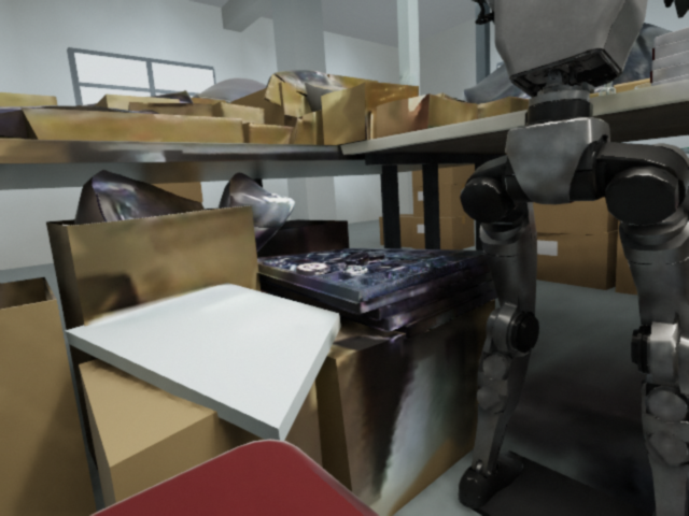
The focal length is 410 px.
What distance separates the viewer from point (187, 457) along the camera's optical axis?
0.524 metres

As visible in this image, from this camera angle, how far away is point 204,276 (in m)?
0.966

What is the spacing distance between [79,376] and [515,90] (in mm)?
1442

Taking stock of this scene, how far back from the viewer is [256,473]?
29.9 centimetres

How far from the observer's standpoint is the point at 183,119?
0.988 m

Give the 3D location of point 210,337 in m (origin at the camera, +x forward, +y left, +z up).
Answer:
(0.718, 0.235, -0.139)

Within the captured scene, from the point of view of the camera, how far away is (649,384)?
2.316 feet

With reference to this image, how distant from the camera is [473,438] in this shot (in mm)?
1019

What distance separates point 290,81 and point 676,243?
41.91 inches

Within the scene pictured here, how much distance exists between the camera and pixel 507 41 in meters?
0.641

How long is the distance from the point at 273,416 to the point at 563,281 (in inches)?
97.03

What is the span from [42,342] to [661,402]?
42.33 inches

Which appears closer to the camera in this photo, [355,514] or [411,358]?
[355,514]

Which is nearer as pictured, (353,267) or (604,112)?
(604,112)

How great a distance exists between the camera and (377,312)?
809 mm

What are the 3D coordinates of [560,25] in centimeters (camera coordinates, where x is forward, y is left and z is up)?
(58.2, -30.7, 33.1)

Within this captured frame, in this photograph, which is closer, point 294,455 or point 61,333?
point 294,455
